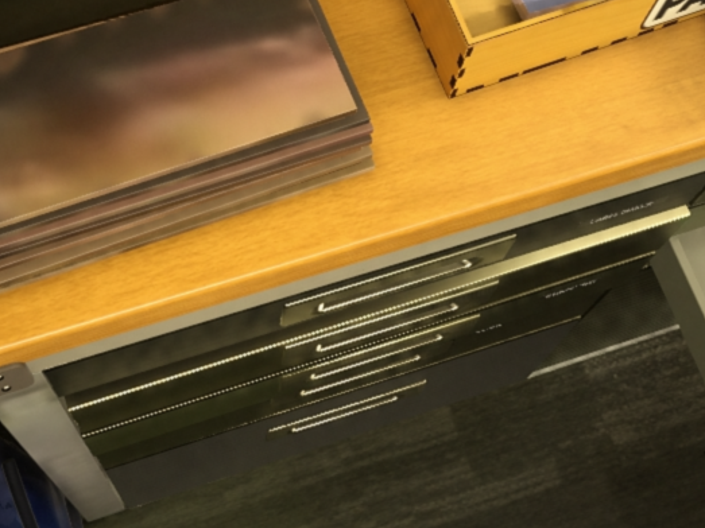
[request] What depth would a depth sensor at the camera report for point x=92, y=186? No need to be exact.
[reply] 75 centimetres.
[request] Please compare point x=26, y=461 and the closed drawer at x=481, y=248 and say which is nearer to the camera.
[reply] The closed drawer at x=481, y=248.
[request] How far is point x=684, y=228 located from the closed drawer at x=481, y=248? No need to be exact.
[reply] 29 centimetres.
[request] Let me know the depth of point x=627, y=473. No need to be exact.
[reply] 178 centimetres.
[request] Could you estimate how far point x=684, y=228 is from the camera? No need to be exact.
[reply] 112 centimetres.
